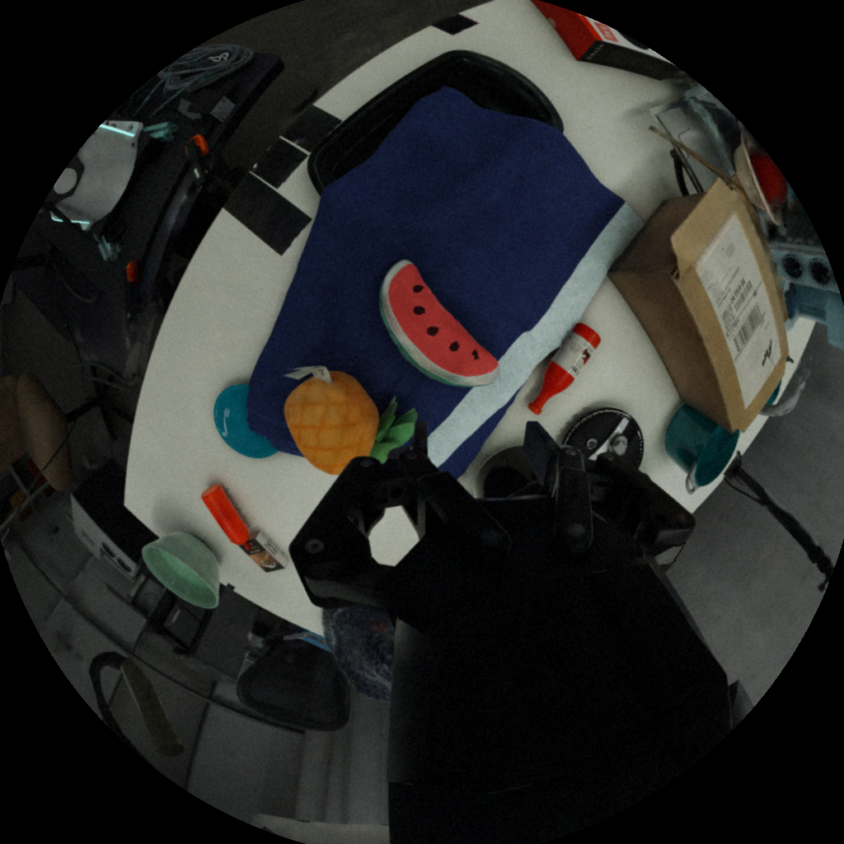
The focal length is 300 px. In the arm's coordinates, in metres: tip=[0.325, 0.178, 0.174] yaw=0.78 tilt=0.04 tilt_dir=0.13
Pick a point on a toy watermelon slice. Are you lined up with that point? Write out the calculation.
Toy watermelon slice: pixel (438, 358)
Spot straight below the gripper: (454, 382)
Error right in the image ≈ -0.015 m
Error up in the image ≈ 0.025 m
Image right, in the arm's axes = (cos(yaw), sin(yaw)) = (cos(0.78), sin(0.78)) = (0.711, 0.703)
Image up, in the arm's axes = (-sin(yaw), cos(yaw)) = (-0.703, 0.711)
Move = error right × image right + error up × image up = -0.015 × (0.711, 0.703) + 0.025 × (-0.703, 0.711) = (-0.028, 0.007) m
New position = tip + move = (0.325, 0.178) + (-0.028, 0.007) = (0.297, 0.185) m
Distance to move = √((-0.028)² + 0.007²) = 0.029 m
Lined up (within 0.02 m)? 0.029 ≥ 0.02, so no
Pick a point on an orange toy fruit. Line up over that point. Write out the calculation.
Orange toy fruit: pixel (343, 414)
Spot straight below the gripper: (454, 382)
Error right in the image ≈ -0.094 m
Error up in the image ≈ -0.014 m
Image right, in the arm's axes = (cos(yaw), sin(yaw)) = (cos(0.78), sin(0.78)) = (0.711, 0.703)
Image up, in the arm's axes = (-sin(yaw), cos(yaw)) = (-0.703, 0.711)
Move = error right × image right + error up × image up = -0.094 × (0.711, 0.703) + (-0.014) × (-0.703, 0.711) = (-0.057, -0.076) m
New position = tip + move = (0.325, 0.178) + (-0.057, -0.076) = (0.268, 0.102) m
Distance to move = √((-0.057)² + (-0.076)²) = 0.095 m
Lined up before the move (within 0.02 m)? 0.095 ≥ 0.02, so no
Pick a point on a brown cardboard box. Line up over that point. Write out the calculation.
Brown cardboard box: pixel (713, 284)
Spot straight below the gripper: (454, 382)
Error right in the image ≈ 0.233 m
Error up in the image ≈ 0.122 m
Image right, in the arm's axes = (cos(yaw), sin(yaw)) = (cos(0.78), sin(0.78)) = (0.711, 0.703)
Image up, in the arm's axes = (-sin(yaw), cos(yaw)) = (-0.703, 0.711)
Move = error right × image right + error up × image up = 0.233 × (0.711, 0.703) + 0.122 × (-0.703, 0.711) = (0.080, 0.251) m
New position = tip + move = (0.325, 0.178) + (0.080, 0.251) = (0.405, 0.429) m
Distance to move = √(0.080² + 0.251²) = 0.263 m
Lined up before the move (within 0.02 m)? 0.263 ≥ 0.02, so no
